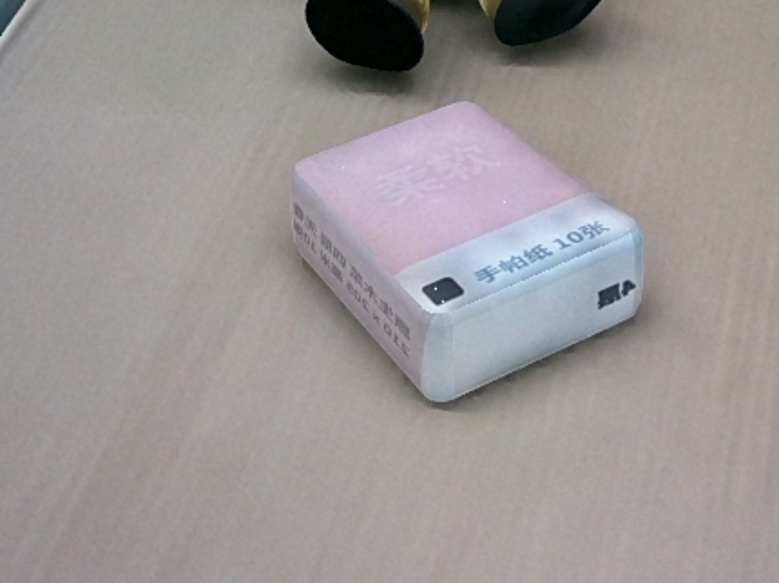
0.03m of clearance, enough for the pink white box located at [482, 270]?
Answer: nope
